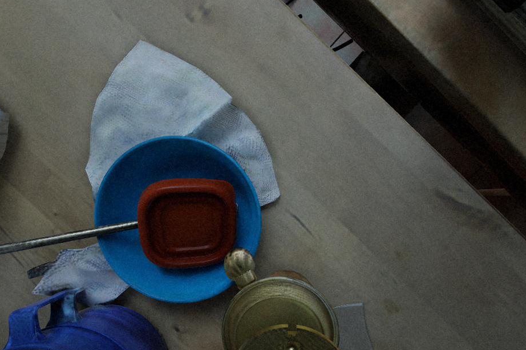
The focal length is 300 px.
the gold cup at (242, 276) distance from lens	18.7 cm
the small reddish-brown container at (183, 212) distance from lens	21.0 cm
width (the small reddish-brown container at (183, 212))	6.6 cm
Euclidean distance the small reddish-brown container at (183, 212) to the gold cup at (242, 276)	6.4 cm
